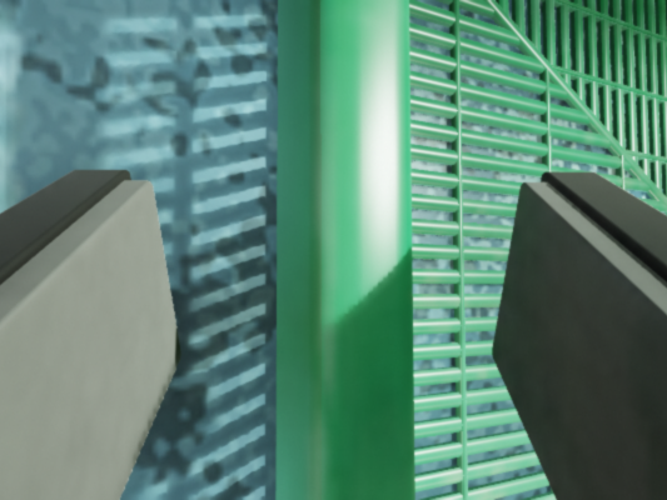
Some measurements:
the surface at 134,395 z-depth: 2.2 inches
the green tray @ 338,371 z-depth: 2.2 inches
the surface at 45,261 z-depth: 1.6 inches
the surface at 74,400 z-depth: 1.7 inches
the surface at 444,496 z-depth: 5.2 inches
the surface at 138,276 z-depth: 2.2 inches
